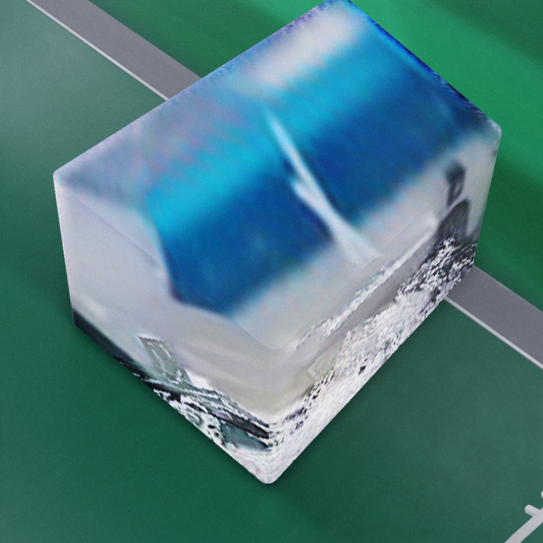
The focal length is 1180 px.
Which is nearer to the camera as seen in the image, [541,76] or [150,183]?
[150,183]

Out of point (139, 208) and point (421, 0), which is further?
point (421, 0)

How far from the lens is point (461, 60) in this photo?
0.874 meters

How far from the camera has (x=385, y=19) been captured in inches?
35.64

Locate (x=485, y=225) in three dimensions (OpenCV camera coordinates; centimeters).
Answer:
(13.6, -2.9, 75.3)

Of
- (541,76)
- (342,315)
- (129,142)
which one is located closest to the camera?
(342,315)

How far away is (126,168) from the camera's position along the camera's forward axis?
604 mm

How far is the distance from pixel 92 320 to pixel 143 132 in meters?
0.109

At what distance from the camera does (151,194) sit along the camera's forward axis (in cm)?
59.2

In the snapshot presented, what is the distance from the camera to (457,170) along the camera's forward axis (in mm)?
622

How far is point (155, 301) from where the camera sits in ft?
1.918

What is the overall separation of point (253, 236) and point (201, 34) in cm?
34.5

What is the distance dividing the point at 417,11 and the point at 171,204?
1.319 ft

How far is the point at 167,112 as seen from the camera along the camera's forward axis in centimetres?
63.7

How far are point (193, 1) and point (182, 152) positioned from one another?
328mm

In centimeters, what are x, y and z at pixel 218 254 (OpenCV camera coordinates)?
(-2.5, -0.8, 56.7)

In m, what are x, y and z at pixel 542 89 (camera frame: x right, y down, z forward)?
(0.196, -0.131, 0.855)

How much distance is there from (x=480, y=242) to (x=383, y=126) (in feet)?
0.447

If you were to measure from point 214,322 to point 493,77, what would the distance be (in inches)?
15.67

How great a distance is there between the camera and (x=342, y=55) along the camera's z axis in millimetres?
684

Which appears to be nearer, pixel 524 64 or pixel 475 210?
pixel 475 210

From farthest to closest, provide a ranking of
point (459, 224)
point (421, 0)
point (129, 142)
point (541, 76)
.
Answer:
point (421, 0) > point (541, 76) > point (459, 224) > point (129, 142)

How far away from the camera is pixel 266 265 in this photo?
0.564 meters
